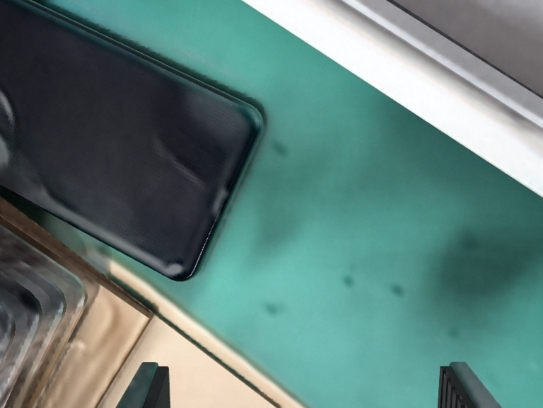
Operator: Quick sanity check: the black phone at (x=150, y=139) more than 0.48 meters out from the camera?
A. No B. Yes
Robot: A.
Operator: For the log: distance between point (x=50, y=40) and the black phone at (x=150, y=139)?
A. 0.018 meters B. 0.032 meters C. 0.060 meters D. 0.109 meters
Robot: C.
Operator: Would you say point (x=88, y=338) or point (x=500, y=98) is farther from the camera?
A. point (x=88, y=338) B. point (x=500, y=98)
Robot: A.
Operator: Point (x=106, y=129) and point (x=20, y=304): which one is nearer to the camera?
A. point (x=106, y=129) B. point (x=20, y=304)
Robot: B.
